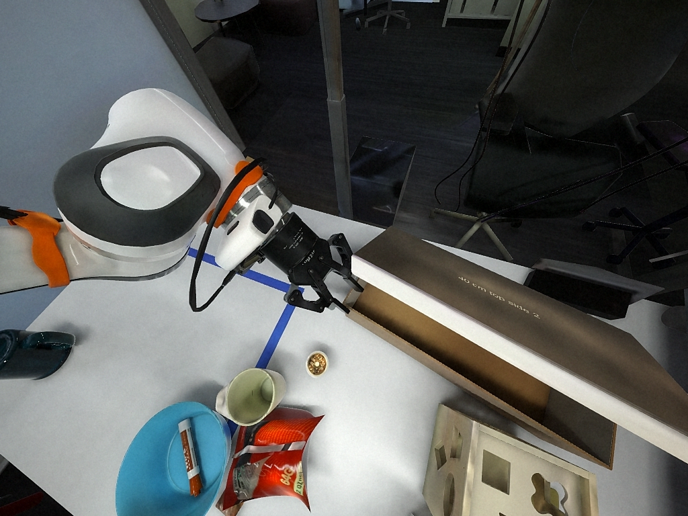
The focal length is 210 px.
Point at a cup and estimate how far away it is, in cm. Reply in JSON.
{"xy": [263, 388], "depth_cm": 44.2}
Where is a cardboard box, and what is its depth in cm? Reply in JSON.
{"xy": [562, 381], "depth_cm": 22.5}
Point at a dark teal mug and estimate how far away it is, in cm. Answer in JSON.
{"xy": [19, 353], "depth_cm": 43.0}
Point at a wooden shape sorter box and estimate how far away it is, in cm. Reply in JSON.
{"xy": [440, 492], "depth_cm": 30.8}
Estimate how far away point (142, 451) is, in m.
0.373
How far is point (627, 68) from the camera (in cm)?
76.8
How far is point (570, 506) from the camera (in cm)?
25.4
